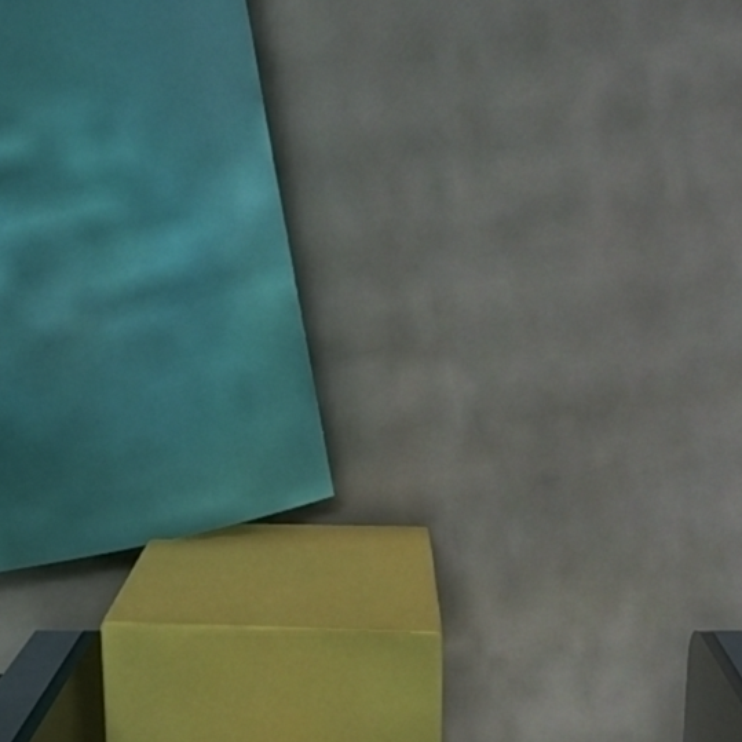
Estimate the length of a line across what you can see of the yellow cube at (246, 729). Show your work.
Actual size ≈ 3.4 cm
Edges: (106, 728), (441, 731)
Size in the image = √((441 − 106)² + (731 − 728)²) = 335 px
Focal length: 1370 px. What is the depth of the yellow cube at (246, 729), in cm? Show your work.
Distance from the camera = focal length × actual size / size in the image = 1370 × 3.4 / 335 = 13.9 cm
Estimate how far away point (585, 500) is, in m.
0.17
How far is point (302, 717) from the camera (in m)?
0.14
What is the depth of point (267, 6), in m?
0.16
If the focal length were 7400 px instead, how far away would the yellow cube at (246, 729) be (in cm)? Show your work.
Distance from the camera = focal length × actual size / size in the image = 7400 × 3.4 / 335 = 75.1 cm
